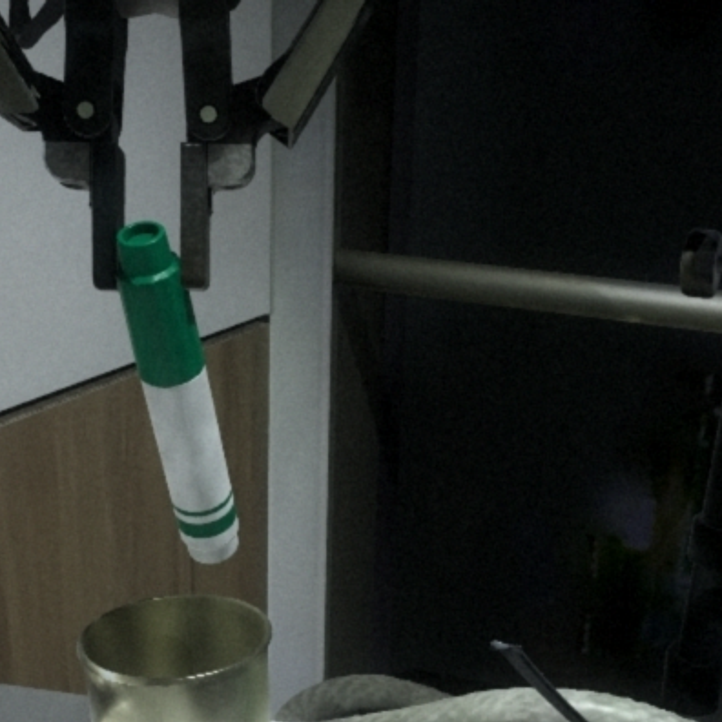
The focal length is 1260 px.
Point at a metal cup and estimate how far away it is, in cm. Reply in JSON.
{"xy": [186, 660], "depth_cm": 43.6}
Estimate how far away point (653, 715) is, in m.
0.464
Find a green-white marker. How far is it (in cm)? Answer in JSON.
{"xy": [190, 423], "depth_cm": 35.5}
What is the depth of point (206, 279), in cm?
33.8
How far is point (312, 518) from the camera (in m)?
1.310
